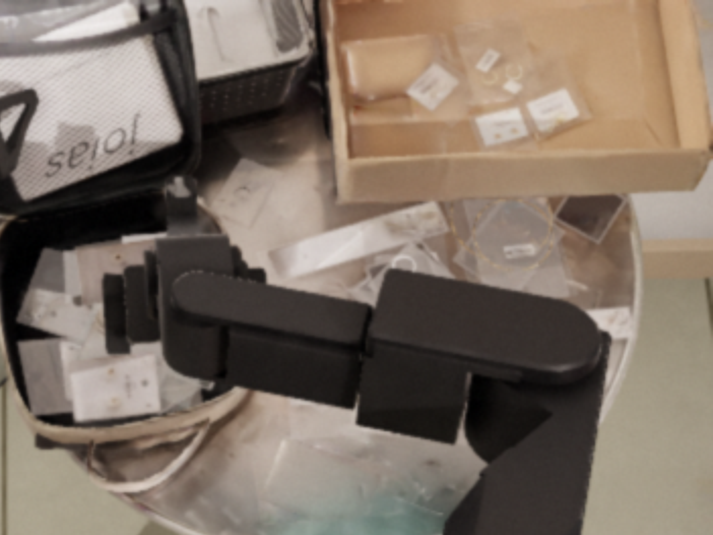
From this photo, how wide is the small packet at (451, 88)?

6 cm

Work out how far the small packet at (451, 88) is from the camera's viewpoint.

217 cm

Find the depth of the cardboard box at (389, 133).

216 cm

Depth reading at the long white card at (319, 257)?

223 cm

